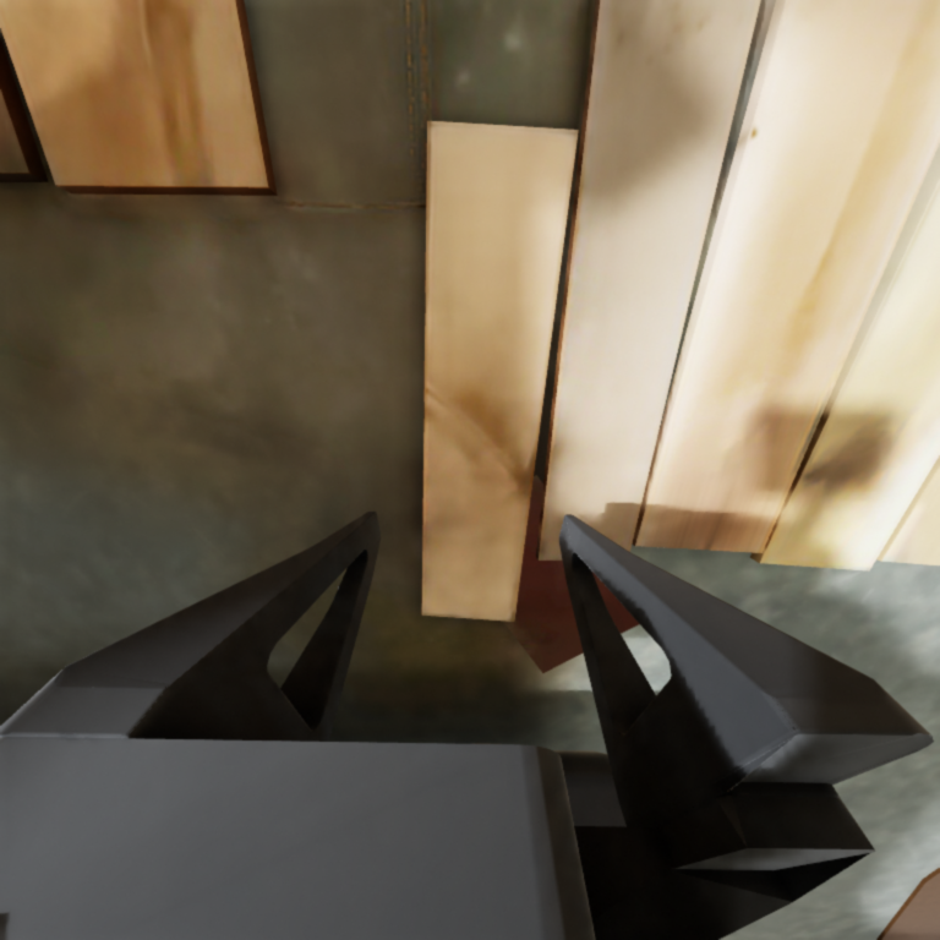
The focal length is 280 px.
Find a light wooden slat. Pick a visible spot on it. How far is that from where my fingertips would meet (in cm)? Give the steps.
Where the fingertips would meet: pixel (470, 527), depth ≈ 11.5 cm
Light wooden slat: pixel (490, 233), depth ≈ 11.1 cm
Ahead = object depth - fingertip depth = 11.1 - 11.5 = -0.4 cm
Right of the fingertips ≈ 0.8 cm
Down from the fingertips ≈ -11.4 cm
Distance = √(ahead² + right² + down²) = √((-0.4)² + 0.8² + (-11.4)²) = 11.4 cm
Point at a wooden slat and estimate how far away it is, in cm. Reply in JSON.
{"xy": [632, 342], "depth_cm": 12.2}
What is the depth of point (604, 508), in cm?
14.4
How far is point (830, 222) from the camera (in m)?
0.110
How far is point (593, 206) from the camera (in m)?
0.108
